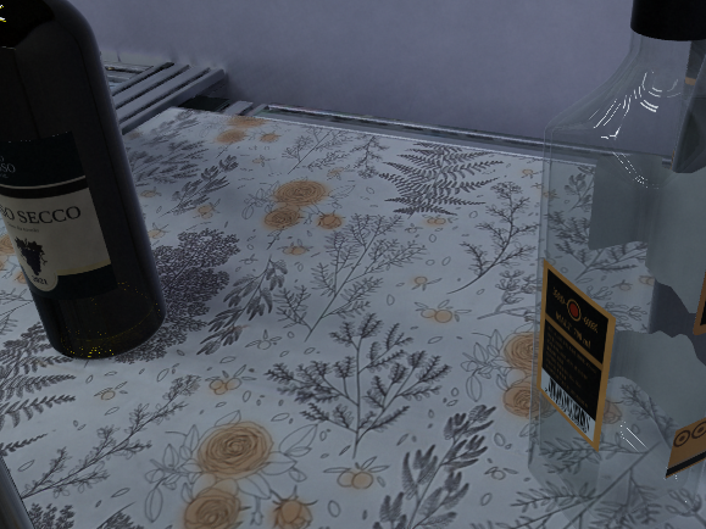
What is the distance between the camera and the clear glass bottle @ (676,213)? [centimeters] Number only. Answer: 25.0
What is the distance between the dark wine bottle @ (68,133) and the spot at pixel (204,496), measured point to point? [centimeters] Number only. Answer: 19.7
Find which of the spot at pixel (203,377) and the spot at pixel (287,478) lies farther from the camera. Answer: spot at pixel (203,377)
